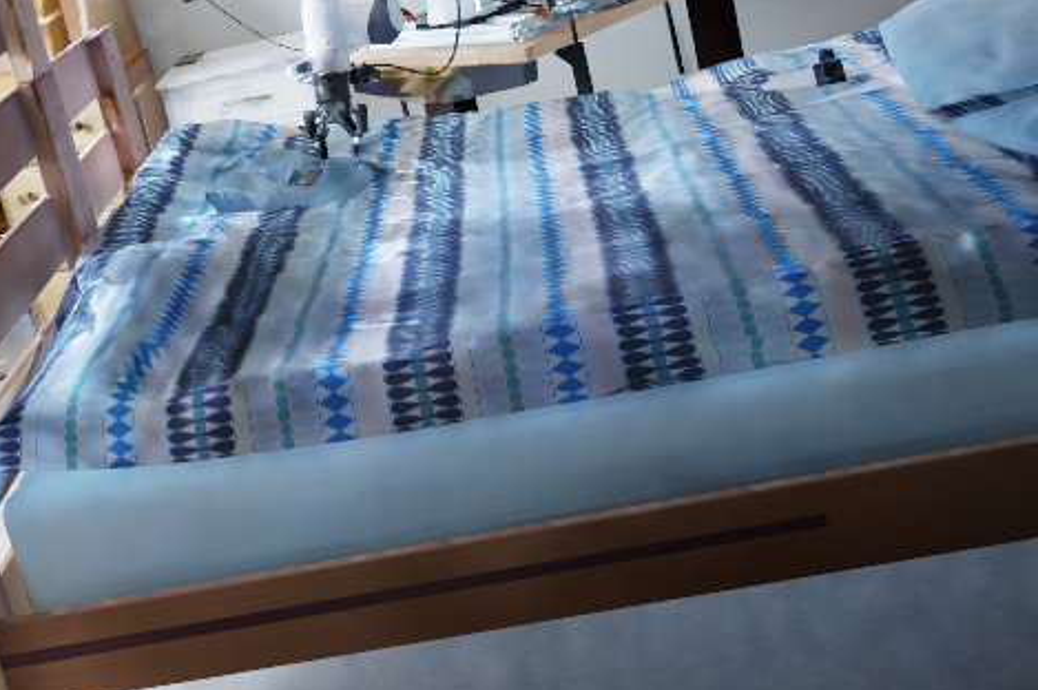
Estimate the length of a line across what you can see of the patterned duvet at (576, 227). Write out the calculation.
True span ≈ 146.4 cm
Endpoints: (51, 336), (986, 142)
Span in the image = sqrt((986 - 51)^2 + (336 - 142)^2) = 955 px
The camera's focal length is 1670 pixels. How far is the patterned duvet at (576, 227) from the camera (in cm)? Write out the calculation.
Depth = focal length * true span / span in the image = 1670 * 146.4 / 955 = 256.0 cm
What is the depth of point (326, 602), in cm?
225.9
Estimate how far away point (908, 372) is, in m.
2.143
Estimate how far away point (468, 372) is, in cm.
220.1
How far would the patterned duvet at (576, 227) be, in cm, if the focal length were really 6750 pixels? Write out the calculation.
Depth = focal length * true span / span in the image = 6750 * 146.4 / 955 = 1034.8 cm
